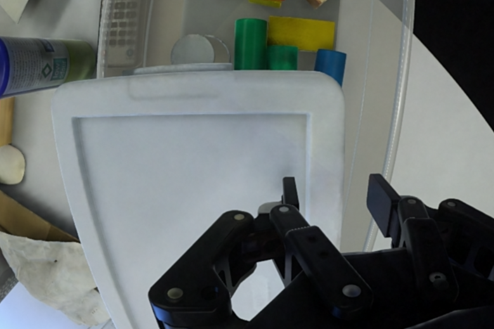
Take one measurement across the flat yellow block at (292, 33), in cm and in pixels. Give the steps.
Physical span ≈ 6.1 cm
Edge pixels: (267, 31), (334, 37)
Apparent span = √((334 − 267)² + (37 − 31)²) = 67 px
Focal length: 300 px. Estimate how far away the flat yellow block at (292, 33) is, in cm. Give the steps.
Distance = focal length × physical span ÷ apparent span = 300 × 6.1 ÷ 67 = 27.3 cm
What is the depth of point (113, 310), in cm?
20.8
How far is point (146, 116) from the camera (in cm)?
17.3
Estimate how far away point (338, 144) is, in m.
0.172
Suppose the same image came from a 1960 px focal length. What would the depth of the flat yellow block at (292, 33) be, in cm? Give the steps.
Distance = focal length × physical span ÷ apparent span = 1960 × 6.1 ÷ 67 = 178.4 cm
